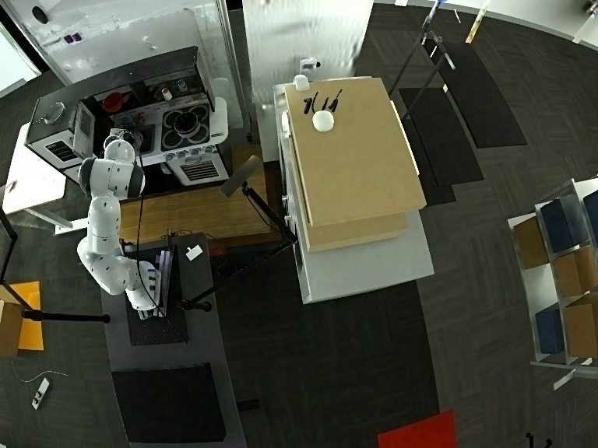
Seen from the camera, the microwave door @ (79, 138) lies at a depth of 102.5 cm.
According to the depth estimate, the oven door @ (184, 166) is 157.2 cm from the camera.
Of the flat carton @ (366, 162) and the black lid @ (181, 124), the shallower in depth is the flat carton.
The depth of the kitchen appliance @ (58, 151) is 110.6 cm.
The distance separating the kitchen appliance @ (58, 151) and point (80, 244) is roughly 61.2 cm.
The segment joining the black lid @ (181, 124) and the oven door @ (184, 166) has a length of 30.7 cm.
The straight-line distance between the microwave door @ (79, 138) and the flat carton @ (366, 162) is 116.0 cm.
